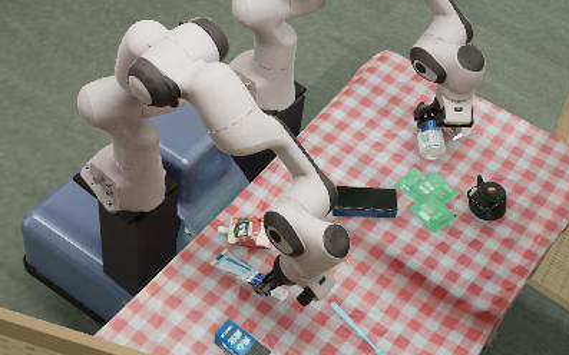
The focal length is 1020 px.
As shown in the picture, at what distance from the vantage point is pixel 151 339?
2274 mm

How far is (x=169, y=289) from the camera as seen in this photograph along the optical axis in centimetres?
236.5

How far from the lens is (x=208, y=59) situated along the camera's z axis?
1975 millimetres

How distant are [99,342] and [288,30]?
5.227ft

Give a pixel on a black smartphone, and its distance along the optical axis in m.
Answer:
[354,202], 2.527 m

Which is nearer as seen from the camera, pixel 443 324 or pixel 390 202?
pixel 443 324

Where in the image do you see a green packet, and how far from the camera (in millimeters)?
(439, 186), 2638 millimeters

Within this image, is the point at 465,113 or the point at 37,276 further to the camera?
the point at 37,276

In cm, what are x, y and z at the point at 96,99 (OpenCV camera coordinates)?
(-40.9, -17.0, 221.6)

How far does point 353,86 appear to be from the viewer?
2.868 meters

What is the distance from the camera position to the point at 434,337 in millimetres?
2344

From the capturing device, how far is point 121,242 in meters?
2.606

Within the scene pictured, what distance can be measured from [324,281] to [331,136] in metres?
0.673

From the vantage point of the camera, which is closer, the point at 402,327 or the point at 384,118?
the point at 402,327

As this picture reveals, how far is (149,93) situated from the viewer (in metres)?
1.930

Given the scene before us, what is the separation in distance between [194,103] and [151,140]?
0.443 m

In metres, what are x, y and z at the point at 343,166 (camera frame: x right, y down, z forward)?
(0.154, -0.028, 2.665)

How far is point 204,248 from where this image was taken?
245.2 centimetres

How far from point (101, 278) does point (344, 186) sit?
0.750m
